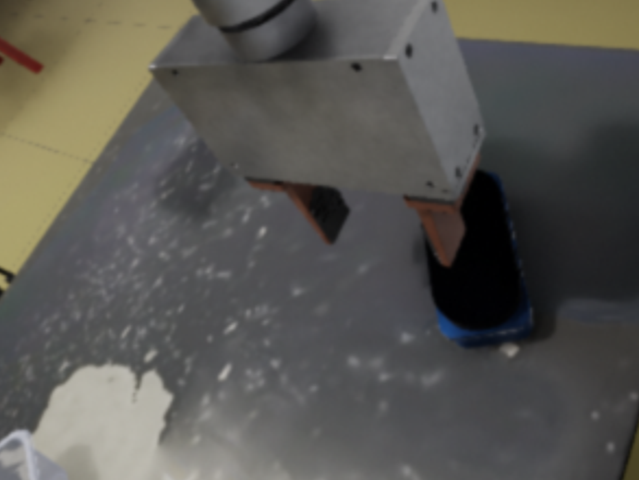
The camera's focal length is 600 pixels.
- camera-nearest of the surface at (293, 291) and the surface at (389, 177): surface at (389, 177)
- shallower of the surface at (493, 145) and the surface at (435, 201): surface at (435, 201)
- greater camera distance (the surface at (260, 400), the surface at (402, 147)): surface at (260, 400)
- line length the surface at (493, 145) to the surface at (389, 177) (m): 0.246
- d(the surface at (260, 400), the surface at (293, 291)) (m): 0.090
